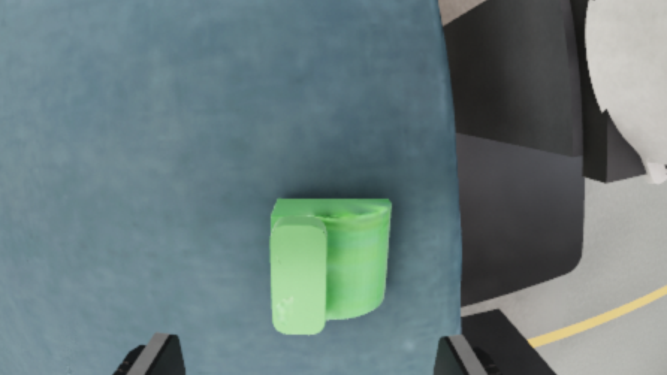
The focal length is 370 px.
**Question:** The green toy block is how far from the camera? (Unit: cm) Digits only.
**Answer:** 18.6

**Question:** Is the spot at pixel (317, 283) positioned less than 10 cm from the arm's fingertips? Return a boolean.
**Answer:** True

**Question:** What move in the plane at right angles to the fingers makes the tool tip face the green toy block head-on? (Unit: cm) Digits only. Positive means right and down.
**Answer:** +1.6, -0.9

**Question:** Please report the distance between the lens and the spot at pixel (564, 126). (Unit: cm) Digits only.
**Answer:** 22.7

